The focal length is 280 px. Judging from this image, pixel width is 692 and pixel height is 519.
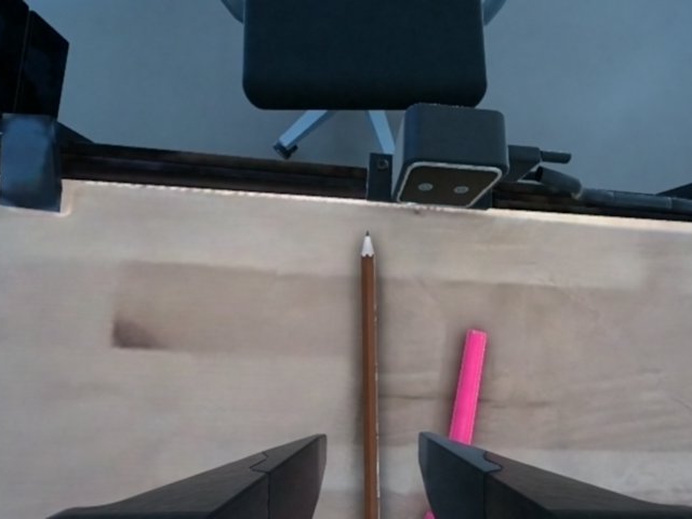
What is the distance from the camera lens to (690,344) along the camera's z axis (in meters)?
0.151

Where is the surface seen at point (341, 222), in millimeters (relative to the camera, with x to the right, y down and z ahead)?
(-2, -22, 165)

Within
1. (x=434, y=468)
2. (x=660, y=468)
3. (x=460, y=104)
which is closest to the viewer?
(x=434, y=468)

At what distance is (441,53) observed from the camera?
1.739 ft

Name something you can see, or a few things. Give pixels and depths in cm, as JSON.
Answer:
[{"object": "brown pencil", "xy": [368, 421], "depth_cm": 14.5}, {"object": "pink highlighter", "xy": [463, 400], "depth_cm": 14.4}]

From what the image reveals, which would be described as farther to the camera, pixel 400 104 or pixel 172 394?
pixel 400 104

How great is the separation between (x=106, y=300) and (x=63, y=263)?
0.031m

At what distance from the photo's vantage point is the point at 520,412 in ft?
0.495

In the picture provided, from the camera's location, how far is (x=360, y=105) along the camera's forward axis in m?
0.567

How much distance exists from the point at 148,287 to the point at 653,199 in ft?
0.991

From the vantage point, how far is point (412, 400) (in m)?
0.154

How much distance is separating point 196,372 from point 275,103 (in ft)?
1.821

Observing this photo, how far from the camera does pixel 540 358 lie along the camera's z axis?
0.153 metres

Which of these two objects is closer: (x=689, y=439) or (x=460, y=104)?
(x=689, y=439)

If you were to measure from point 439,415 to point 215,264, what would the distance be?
0.151m

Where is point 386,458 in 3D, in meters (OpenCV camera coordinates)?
(0.023, 0.109, 0.151)

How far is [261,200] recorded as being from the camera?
0.550ft

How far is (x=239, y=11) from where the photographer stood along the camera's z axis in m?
0.630
